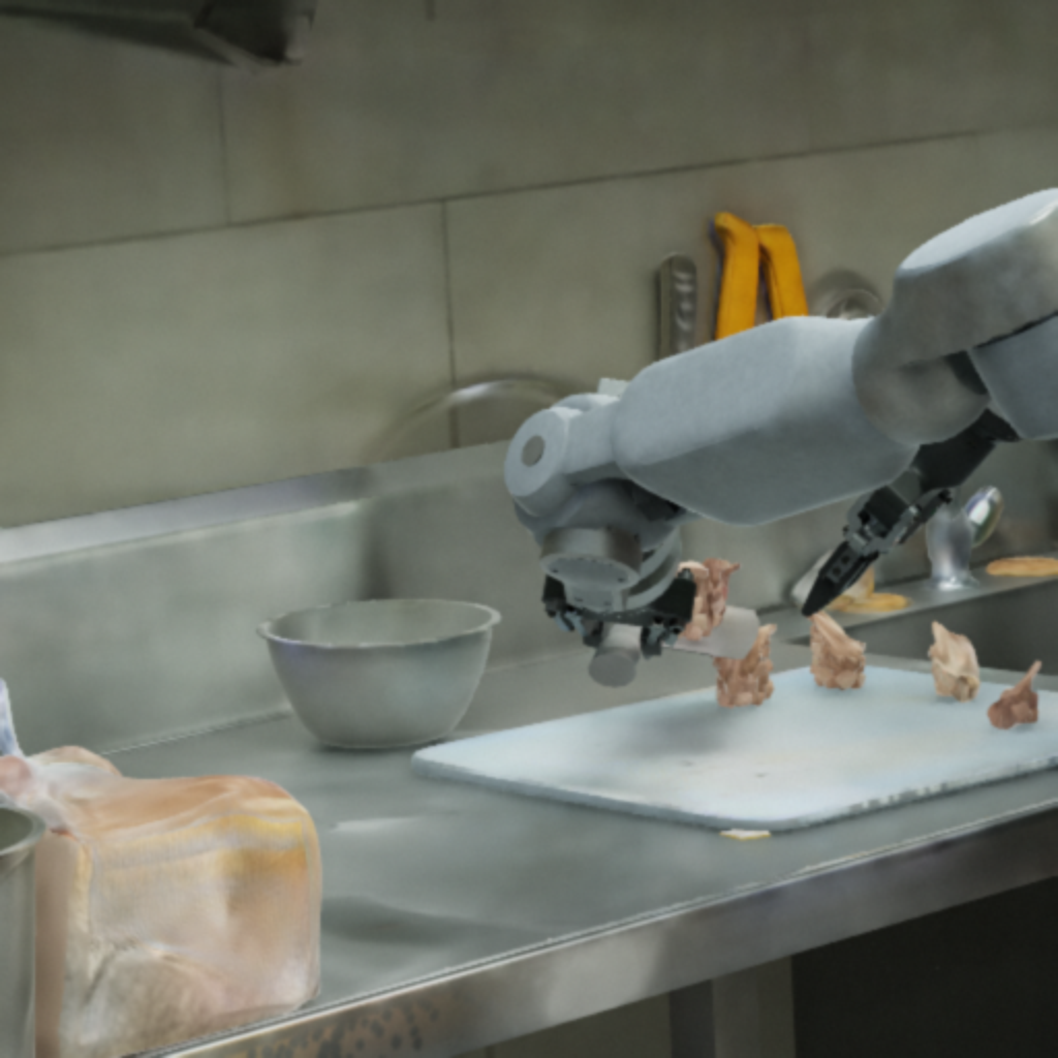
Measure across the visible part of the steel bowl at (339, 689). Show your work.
Actual size ≈ 13.9 cm
Opposite edges: (276, 673), (481, 673)
Apparent size = 481 - 276 = 205 px
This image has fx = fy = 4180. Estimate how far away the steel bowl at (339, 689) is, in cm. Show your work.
Distance = focal length * actual size / apparent size = 4180 * 13.9 / 205 = 283.4 cm
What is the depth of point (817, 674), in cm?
290.5
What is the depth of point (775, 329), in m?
2.22
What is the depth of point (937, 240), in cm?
213.0
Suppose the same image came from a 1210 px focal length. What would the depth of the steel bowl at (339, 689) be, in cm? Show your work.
Distance = focal length * actual size / apparent size = 1210 * 13.9 / 205 = 82.0 cm
